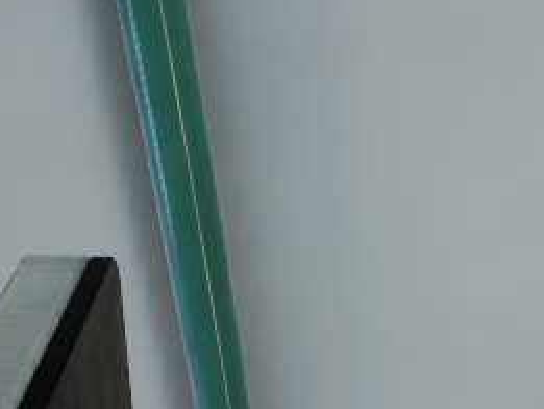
### How far is pixel (x=138, y=397) from me, looking through this camera?
8.3 inches

### what is distance of pixel (x=378, y=276) to the camera
7.7 inches

### Using depth, how far is pixel (x=457, y=226) from pixel (x=138, y=397)?
2.5 inches

### Find the depth of pixel (x=334, y=126).
7.0 inches

### I need to know: is pixel (x=447, y=63) over 4.5 inches from the camera?
yes

### What distance is pixel (x=380, y=368) from the camera at?
8.1 inches

### Pixel (x=336, y=328) is less than 10 inches from camera, true?
yes

